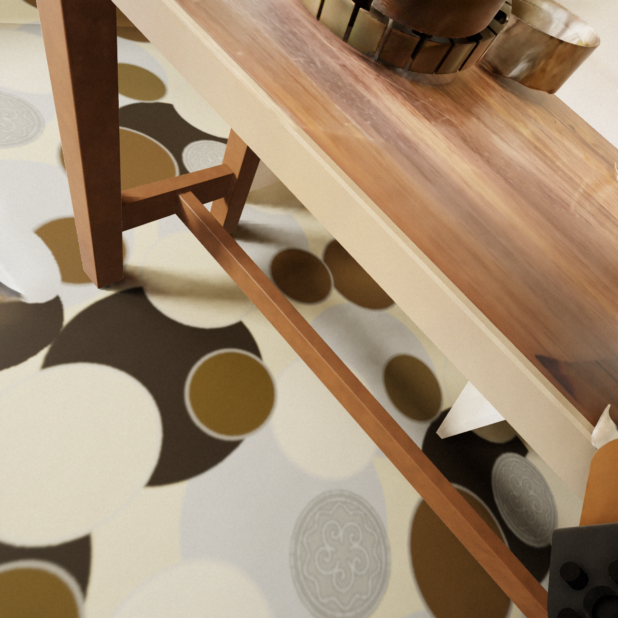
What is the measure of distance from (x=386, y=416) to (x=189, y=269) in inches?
15.90

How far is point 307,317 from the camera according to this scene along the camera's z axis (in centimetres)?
66.5

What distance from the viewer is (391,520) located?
21.13 inches

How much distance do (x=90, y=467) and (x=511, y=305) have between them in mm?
487

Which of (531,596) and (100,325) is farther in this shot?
(100,325)

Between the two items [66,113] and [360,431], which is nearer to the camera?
[66,113]

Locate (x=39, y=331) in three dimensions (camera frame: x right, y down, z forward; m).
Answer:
(-0.360, 0.031, 0.476)

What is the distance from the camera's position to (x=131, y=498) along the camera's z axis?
0.425 metres

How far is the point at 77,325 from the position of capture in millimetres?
498

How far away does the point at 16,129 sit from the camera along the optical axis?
24.39 inches

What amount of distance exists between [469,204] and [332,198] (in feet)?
0.207

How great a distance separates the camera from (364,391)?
18.03 inches

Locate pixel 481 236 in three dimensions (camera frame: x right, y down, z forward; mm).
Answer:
(67, -28, 139)

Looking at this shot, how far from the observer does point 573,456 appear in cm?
11.1

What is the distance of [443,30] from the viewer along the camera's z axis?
16.7 centimetres

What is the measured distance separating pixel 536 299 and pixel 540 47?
218 mm

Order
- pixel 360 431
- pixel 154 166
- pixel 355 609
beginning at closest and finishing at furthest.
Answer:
pixel 355 609
pixel 360 431
pixel 154 166

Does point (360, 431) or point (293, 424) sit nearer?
point (293, 424)

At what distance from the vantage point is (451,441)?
2.145 feet

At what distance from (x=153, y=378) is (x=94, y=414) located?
0.269 feet

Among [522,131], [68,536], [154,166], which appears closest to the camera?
[522,131]

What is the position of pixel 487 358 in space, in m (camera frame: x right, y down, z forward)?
(0.058, 0.016, 0.115)

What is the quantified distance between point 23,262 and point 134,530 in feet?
1.305
